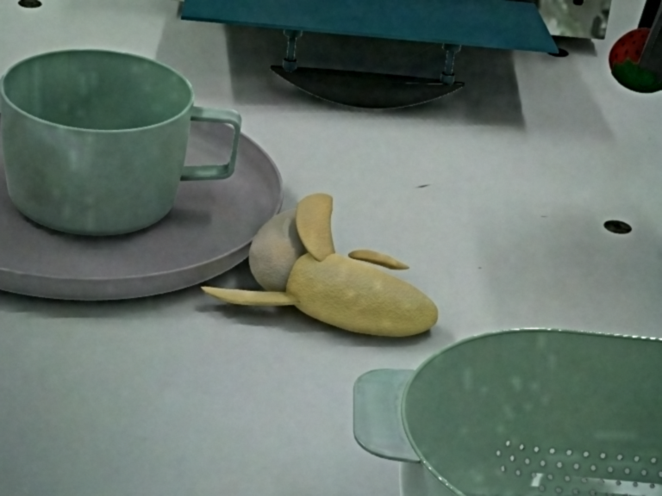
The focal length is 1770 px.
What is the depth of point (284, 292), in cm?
108.5
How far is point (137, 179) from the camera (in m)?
1.12
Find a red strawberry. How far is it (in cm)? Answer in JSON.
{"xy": [627, 70], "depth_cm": 118.3}
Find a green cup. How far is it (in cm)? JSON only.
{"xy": [81, 106], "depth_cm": 121.1}
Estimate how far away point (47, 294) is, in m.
1.07
